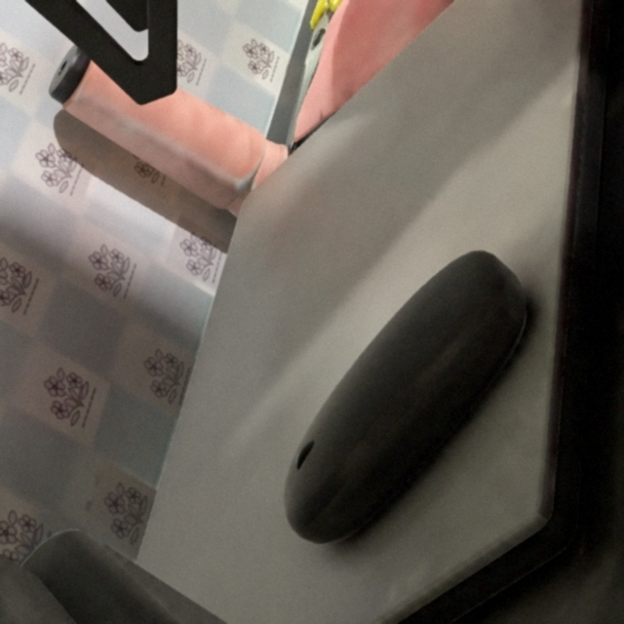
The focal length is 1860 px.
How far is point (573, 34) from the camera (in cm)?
68.9
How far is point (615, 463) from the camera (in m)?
0.531
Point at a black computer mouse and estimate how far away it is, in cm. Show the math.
Location: (327, 502)
Edge pixels: (290, 528), (510, 270)
Size in the image = √((510 - 290)² + (528 - 270)²) = 339 px
Real size ≈ 10.8 cm
Distance from the camera = focal length · real size / size in the image = 1860 · 10.8 / 339 = 59.3 cm
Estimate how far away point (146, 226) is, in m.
0.939
